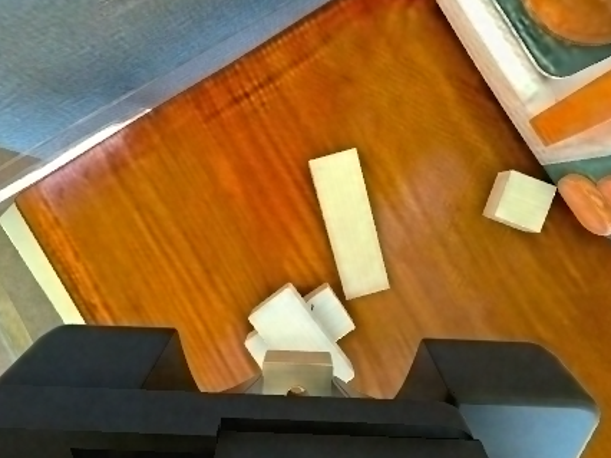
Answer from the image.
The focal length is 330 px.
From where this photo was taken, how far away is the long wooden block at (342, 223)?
20.3 cm.
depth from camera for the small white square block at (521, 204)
19.8 cm.
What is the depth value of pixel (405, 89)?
20.8 cm.
